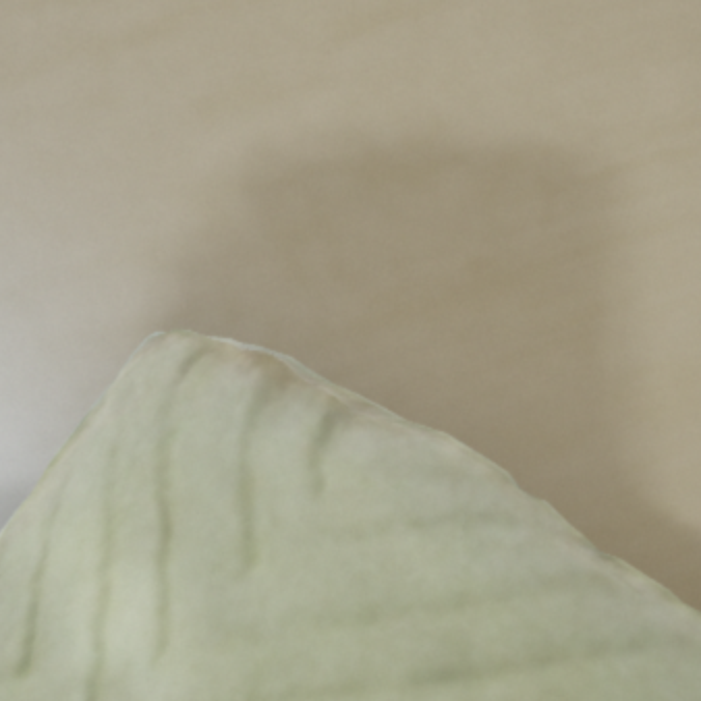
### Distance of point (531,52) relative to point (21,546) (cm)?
About 14.2 centimeters.

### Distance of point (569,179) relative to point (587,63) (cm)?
About 2.7 centimeters.

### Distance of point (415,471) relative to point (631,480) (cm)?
About 7.2 centimeters.

